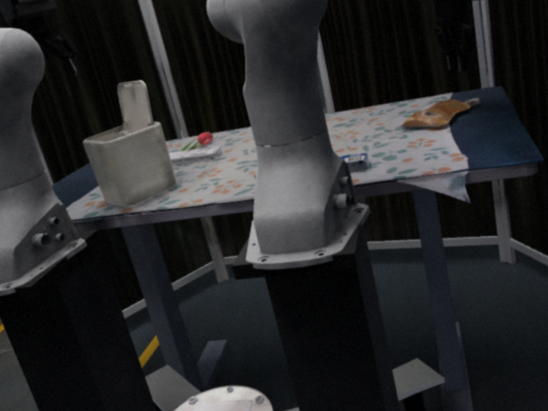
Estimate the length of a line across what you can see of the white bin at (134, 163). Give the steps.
Real span ≈ 17.0 cm
Opposite edges: (88, 158), (162, 131)
Apparent span = √((162 - 88)² + (158 - 131)²) = 79 px
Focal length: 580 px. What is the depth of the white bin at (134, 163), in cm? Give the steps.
Distance = focal length × real span / apparent span = 580 × 17.0 / 79 = 124.8 cm
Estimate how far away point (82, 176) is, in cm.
159.7
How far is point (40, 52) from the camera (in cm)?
91.7
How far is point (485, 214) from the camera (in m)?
2.024
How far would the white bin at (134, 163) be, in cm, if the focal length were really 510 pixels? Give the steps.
Distance = focal length × real span / apparent span = 510 × 17.0 / 79 = 109.7 cm
